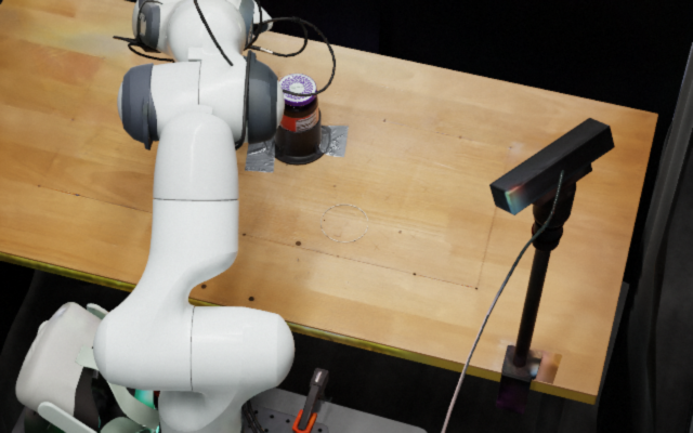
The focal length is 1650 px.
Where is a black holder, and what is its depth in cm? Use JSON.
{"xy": [293, 148], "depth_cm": 277.4}
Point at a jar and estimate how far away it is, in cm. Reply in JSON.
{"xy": [301, 116], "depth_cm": 271.6}
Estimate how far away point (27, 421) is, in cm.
248.2
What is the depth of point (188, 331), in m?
2.071
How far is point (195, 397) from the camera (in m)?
2.172
